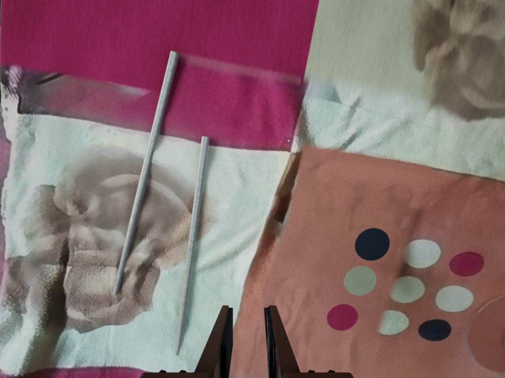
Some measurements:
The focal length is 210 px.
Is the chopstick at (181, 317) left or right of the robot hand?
Left
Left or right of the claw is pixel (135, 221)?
Left
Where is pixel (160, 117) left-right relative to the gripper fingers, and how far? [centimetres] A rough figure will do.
Left by 8 centimetres
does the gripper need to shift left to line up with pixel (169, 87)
Yes
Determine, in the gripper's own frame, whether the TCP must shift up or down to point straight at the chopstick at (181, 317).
Down
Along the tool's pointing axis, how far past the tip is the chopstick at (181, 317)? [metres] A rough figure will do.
About 0.09 metres
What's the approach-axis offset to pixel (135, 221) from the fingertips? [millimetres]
About 69 millimetres
